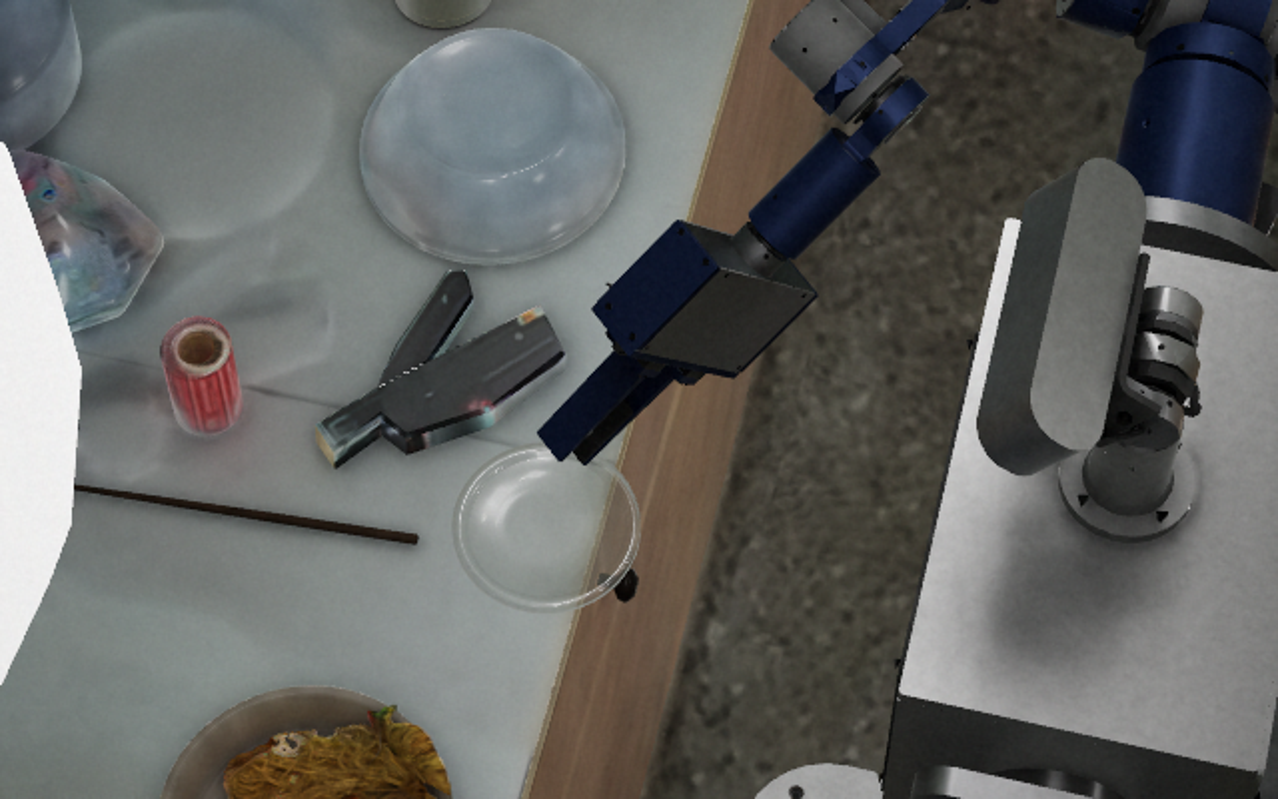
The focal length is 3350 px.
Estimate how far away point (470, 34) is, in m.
2.453
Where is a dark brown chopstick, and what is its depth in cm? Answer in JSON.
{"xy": [348, 528], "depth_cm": 230.9}
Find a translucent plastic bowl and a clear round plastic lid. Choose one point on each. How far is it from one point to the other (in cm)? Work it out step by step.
Translucent plastic bowl: at (488, 146), depth ≈ 240.7 cm
Clear round plastic lid: at (532, 518), depth ≈ 231.6 cm
Offset in the image plane ≈ 26.6 cm
Depth offset = 240.7 − 231.6 = 9.1 cm
Total distance = √(offset in the image plane² + depth offset²) = √(26.6² + 9.1²) = 28.1 cm
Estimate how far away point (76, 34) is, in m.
2.490
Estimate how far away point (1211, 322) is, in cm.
172.0
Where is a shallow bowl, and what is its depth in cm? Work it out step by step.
Position in the image: (184, 778)
Edge pixels: (168, 775), (369, 695)
Size in the image = √((369 − 168)² + (775 − 695)²) = 216 px
Physical size ≈ 14.1 cm
Distance from the camera = focal length × physical size ÷ size in the image = 3350 × 14.1 ÷ 216 = 218.7 cm
